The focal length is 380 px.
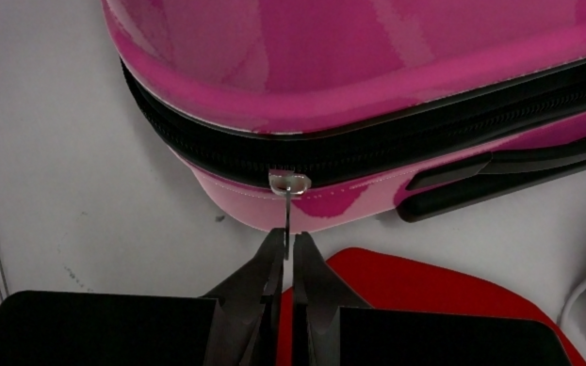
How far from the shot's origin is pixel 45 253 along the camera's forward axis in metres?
0.238

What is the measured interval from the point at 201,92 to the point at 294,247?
5.6 cm

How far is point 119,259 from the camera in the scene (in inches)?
9.32

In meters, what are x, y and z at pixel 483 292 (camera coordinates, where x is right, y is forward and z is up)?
(0.110, 0.217, -0.063)

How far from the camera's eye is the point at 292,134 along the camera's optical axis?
11.7 centimetres

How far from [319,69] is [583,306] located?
0.234 metres

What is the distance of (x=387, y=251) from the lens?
0.239m

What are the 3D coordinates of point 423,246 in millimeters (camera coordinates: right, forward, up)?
(84, 241, -41)

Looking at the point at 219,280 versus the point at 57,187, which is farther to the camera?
the point at 57,187

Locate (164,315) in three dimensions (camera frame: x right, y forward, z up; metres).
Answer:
(-0.011, 0.033, -0.012)

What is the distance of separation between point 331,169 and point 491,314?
149 millimetres

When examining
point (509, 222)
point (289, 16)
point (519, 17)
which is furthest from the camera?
point (509, 222)

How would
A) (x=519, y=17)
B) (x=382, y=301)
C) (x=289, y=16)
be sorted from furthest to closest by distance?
(x=382, y=301), (x=519, y=17), (x=289, y=16)

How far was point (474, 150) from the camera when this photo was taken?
0.160 meters

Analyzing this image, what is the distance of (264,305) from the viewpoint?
7.5 cm

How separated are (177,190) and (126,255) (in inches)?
2.06

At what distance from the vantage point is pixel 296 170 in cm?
13.1

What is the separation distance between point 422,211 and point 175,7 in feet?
0.537

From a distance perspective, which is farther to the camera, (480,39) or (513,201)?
(513,201)

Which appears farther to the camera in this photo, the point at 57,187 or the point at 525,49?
the point at 57,187

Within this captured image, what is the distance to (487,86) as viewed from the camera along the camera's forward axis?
12.4cm

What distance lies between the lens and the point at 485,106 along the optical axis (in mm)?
135

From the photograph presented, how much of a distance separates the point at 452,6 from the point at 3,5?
0.403m
